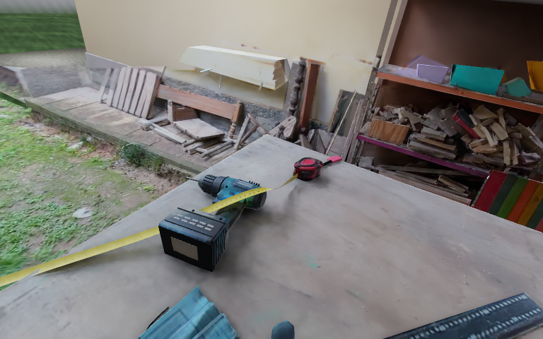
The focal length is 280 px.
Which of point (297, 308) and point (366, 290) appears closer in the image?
point (297, 308)

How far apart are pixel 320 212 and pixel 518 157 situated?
1.32m

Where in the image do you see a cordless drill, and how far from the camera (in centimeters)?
(179, 237), 46.0 centimeters

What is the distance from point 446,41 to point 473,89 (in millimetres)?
441

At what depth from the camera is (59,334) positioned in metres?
0.38

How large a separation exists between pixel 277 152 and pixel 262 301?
50.8 centimetres

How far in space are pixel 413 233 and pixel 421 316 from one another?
0.674 ft

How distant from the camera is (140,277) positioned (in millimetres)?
458

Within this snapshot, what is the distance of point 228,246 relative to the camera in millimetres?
533

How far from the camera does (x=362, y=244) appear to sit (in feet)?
1.88

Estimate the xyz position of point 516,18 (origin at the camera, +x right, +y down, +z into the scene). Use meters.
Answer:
(1.274, -0.788, 1.437)

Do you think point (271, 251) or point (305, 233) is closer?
point (271, 251)

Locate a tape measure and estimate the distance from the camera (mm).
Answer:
[146,233], 507 mm

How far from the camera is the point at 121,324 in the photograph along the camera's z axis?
15.48 inches

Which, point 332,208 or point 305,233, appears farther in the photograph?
point 332,208

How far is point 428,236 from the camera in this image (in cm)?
61.4

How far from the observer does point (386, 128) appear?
1.66 metres

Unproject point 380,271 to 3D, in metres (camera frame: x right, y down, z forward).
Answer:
(0.203, 0.192, 0.518)

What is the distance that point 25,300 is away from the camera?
408 mm
